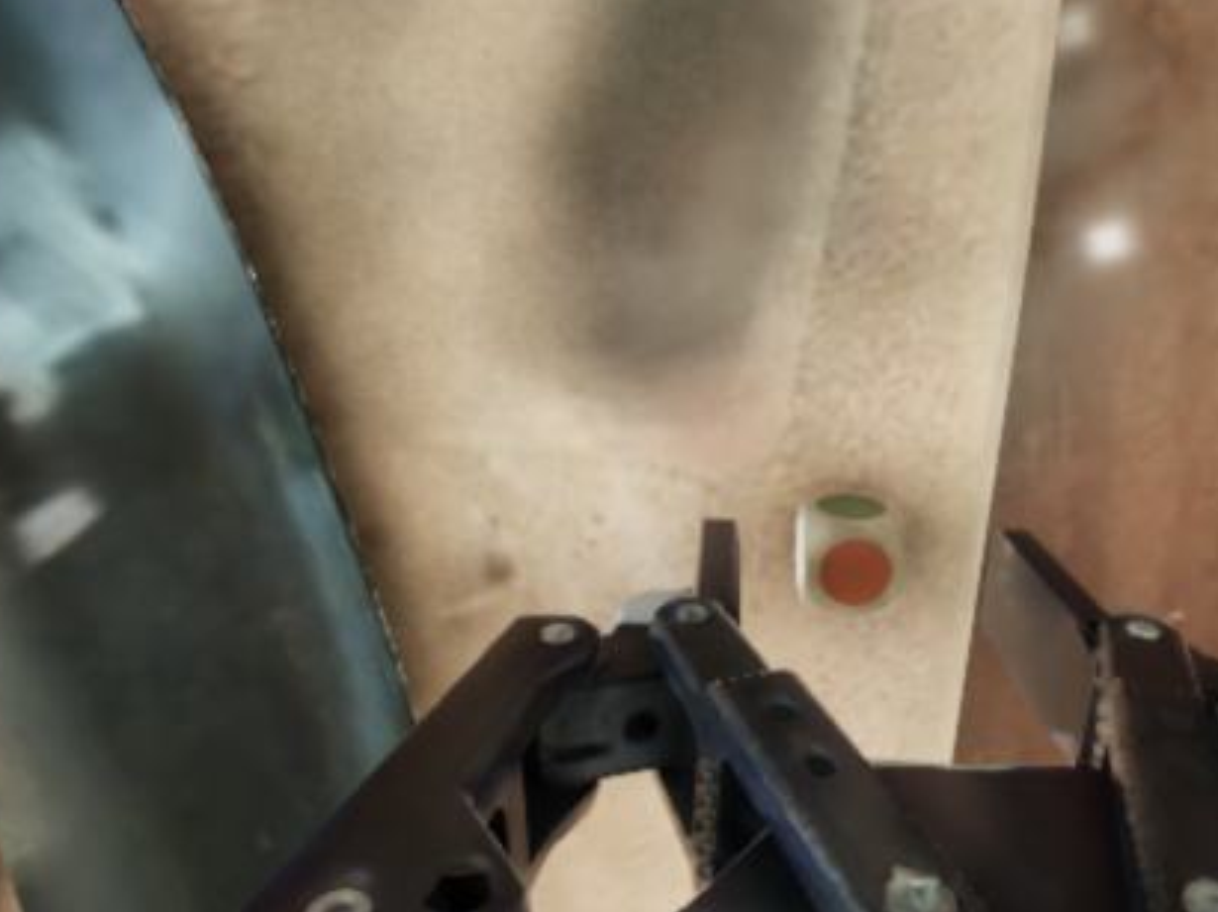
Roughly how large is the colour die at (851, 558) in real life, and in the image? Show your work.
Physical span ≈ 2.8 cm
Edge pixels: (851, 490), (851, 617)
Apparent span = 617 − 490 = 127 px
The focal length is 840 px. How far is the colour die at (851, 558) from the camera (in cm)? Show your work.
Distance from the camera = focal length × physical span ÷ apparent span = 840 × 2.8 ÷ 127 = 18.5 cm
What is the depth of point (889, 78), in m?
0.166
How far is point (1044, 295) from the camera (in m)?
0.185
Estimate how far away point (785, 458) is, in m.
0.188
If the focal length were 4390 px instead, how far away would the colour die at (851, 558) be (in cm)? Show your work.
Distance from the camera = focal length × physical span ÷ apparent span = 4390 × 2.8 ÷ 127 = 96.8 cm
